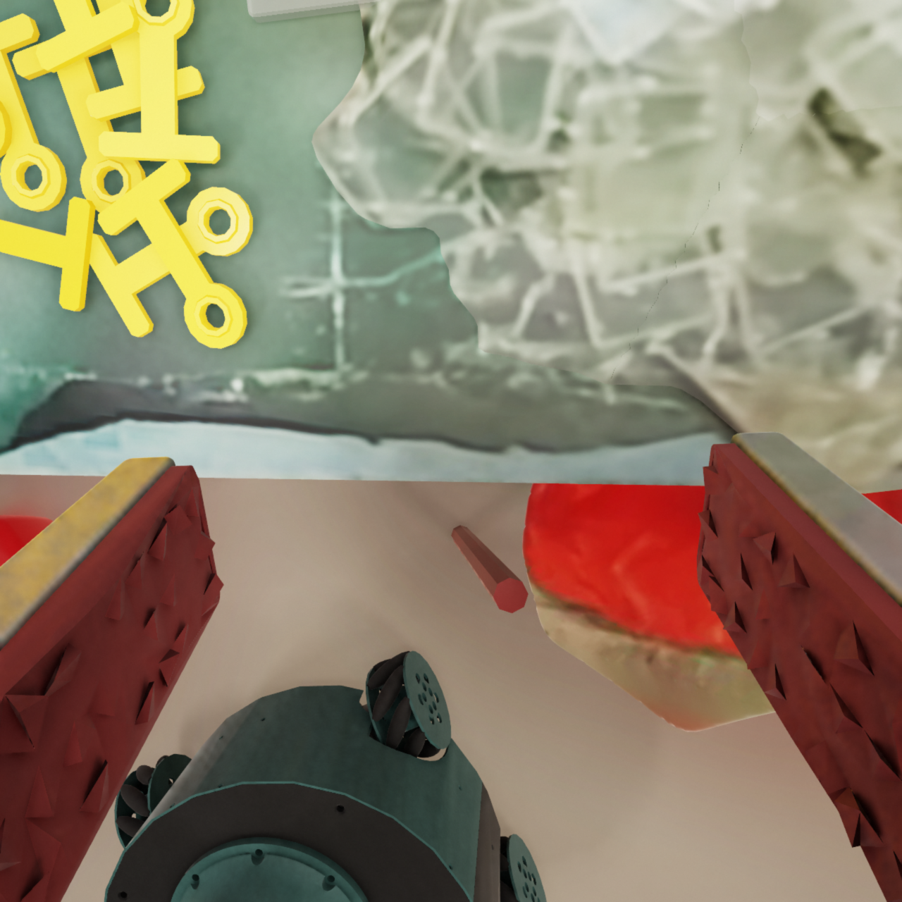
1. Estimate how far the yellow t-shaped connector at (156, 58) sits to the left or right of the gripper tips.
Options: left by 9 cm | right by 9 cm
left by 9 cm
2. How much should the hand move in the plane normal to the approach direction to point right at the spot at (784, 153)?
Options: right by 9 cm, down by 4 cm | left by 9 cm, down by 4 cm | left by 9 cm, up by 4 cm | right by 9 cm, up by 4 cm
right by 9 cm, up by 4 cm
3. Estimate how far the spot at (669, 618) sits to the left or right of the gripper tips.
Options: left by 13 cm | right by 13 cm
right by 13 cm
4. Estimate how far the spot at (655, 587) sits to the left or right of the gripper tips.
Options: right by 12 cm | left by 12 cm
right by 12 cm
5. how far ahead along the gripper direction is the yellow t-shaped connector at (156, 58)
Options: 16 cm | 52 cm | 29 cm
16 cm
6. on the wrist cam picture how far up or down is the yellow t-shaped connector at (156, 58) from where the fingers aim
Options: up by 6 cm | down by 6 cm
up by 6 cm
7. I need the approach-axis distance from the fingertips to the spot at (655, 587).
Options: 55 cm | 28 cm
28 cm
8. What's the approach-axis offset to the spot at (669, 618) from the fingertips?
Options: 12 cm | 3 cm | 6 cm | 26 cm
26 cm
